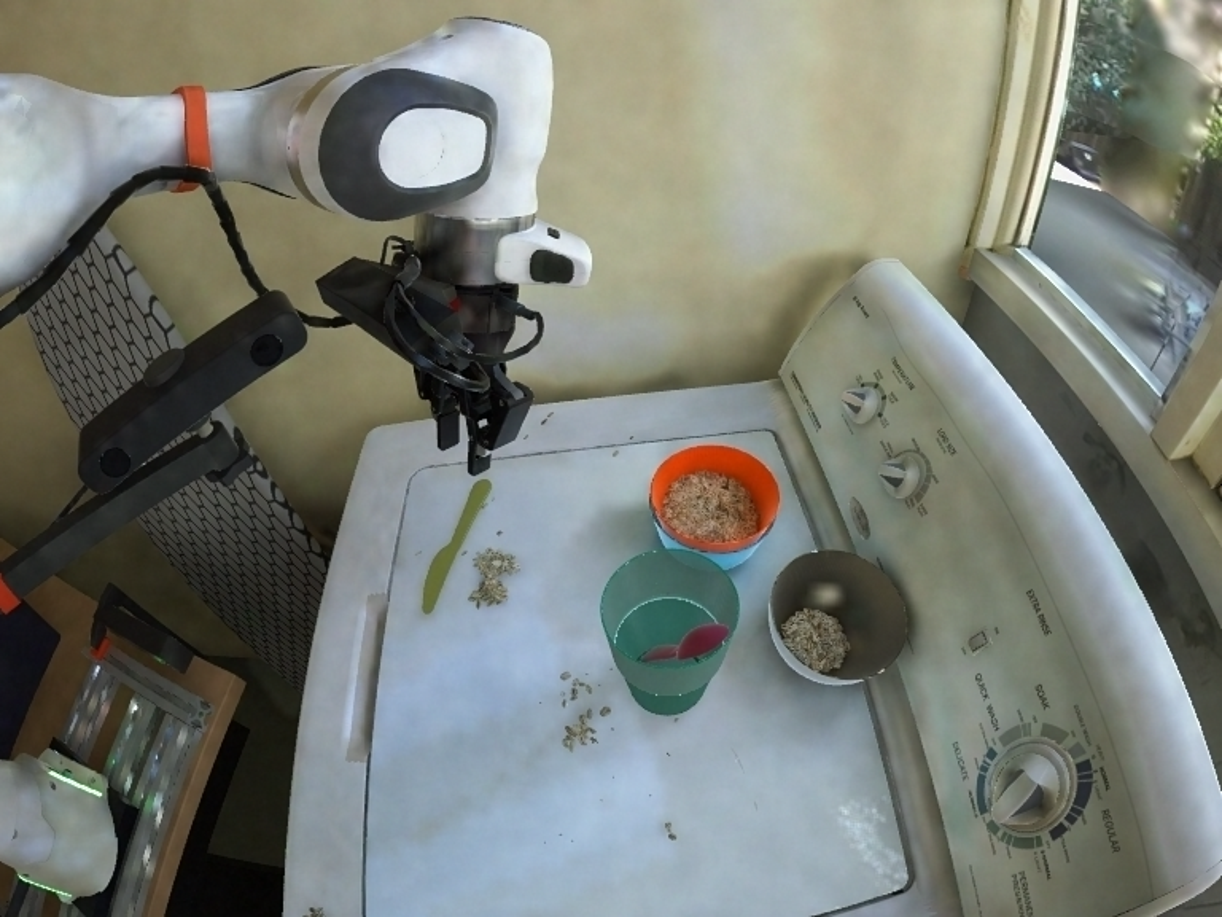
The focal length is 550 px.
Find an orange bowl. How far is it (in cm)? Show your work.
Pixel: (716, 462)
Endpoints: (651, 498), (779, 498)
Span in the image = 779 - 651 = 128 px
True span ~ 11.8 cm
Distance from the camera = focal length * true span / span in the image = 550 * 11.8 / 128 = 50.7 cm
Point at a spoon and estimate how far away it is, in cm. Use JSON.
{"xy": [705, 642], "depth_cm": 31.2}
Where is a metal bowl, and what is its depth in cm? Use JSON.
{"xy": [840, 583], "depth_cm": 46.4}
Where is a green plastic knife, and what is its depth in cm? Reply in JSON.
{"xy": [435, 573], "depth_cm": 52.7}
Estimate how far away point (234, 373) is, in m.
0.27
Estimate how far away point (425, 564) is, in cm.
54.3
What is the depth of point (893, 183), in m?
0.56
